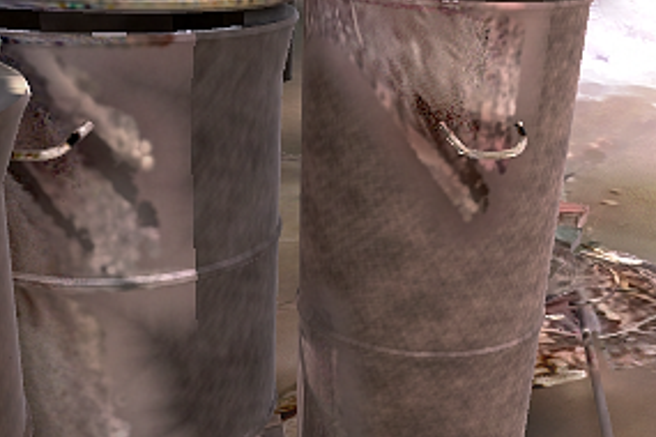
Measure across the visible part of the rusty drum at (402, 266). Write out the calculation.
Actual size ≈ 33.9 cm
Endpoints: (299, 261), (547, 274)
Size in pixels = √((547 - 299)² + (274 - 261)²) = 248 px
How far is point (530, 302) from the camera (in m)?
1.265
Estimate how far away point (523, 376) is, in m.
1.328
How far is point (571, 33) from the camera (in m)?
1.112
